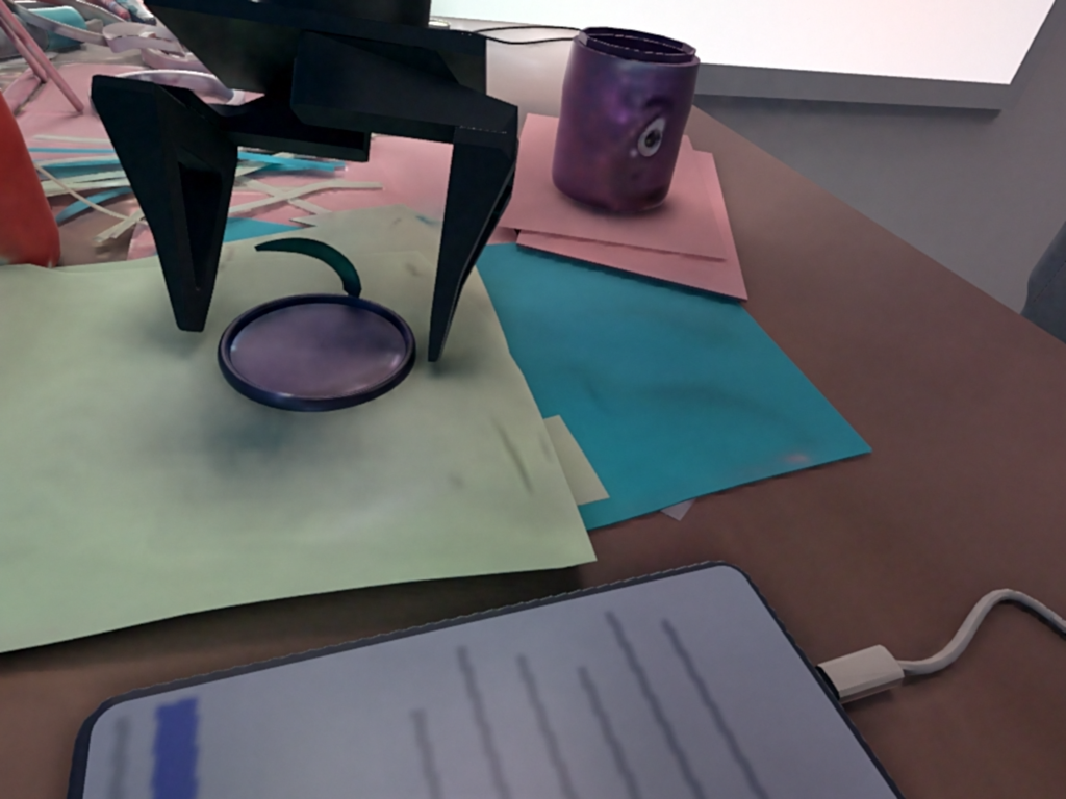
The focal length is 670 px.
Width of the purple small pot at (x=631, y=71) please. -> approximately 6.9 centimeters
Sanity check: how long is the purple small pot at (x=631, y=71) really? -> approximately 10.5 centimeters
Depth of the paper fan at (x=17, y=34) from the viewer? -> approximately 36.6 centimeters
